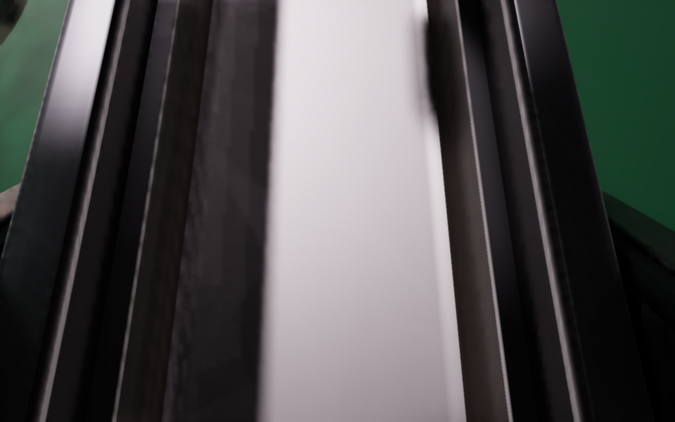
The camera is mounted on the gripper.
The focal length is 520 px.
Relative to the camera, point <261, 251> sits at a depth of 9 centimetres.
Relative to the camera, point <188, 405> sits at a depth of 8 centimetres.
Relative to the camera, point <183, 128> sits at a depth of 10 centimetres.
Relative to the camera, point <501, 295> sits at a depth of 7 centimetres.
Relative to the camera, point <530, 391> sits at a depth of 6 centimetres.
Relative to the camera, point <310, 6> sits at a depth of 12 centimetres.
